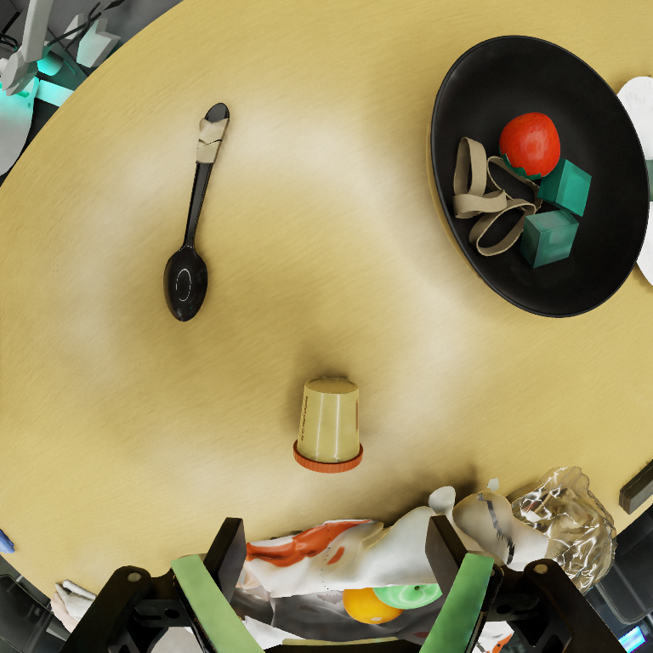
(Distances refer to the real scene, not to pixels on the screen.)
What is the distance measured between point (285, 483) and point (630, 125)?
15.36 inches

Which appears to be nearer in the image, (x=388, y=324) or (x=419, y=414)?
(x=388, y=324)

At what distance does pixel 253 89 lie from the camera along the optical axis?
0.182 metres

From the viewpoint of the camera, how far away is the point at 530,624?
0.064 meters

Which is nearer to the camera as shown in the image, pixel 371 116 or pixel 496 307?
pixel 371 116

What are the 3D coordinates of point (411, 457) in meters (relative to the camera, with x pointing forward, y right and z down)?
(0.263, 0.073, 0.113)

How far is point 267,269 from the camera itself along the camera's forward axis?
0.218m

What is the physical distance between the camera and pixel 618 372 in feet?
0.814

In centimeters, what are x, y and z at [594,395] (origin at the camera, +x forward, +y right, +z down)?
(25.4, 27.2, 7.0)

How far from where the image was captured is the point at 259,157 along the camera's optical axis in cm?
19.6

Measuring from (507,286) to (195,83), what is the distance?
25.3cm

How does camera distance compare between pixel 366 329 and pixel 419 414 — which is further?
pixel 419 414

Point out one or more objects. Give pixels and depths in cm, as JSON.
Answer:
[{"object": "yellow container", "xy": [320, 407], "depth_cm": 20.5}, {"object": "red strawberry", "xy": [530, 158], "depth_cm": 15.9}, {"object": "black spoon", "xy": [188, 273], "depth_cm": 20.7}, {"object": "grey teal block", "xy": [543, 241], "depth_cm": 17.3}]

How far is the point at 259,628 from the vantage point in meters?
0.240

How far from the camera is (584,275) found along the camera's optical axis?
179 millimetres

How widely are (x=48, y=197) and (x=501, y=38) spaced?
0.344 meters

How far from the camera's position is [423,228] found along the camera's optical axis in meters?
0.211

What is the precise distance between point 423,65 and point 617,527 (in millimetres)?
712
